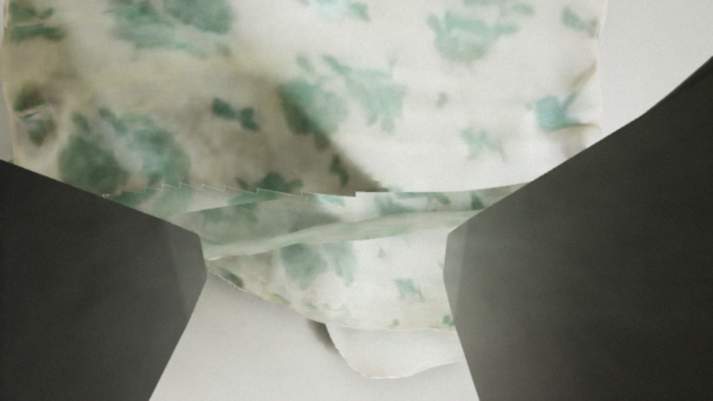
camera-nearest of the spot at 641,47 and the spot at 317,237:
the spot at 317,237
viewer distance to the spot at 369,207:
15.5 centimetres
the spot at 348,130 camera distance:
10.0 centimetres
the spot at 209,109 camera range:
9.7 centimetres
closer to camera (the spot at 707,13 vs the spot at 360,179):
the spot at 360,179
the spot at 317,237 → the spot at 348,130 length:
3.5 centimetres
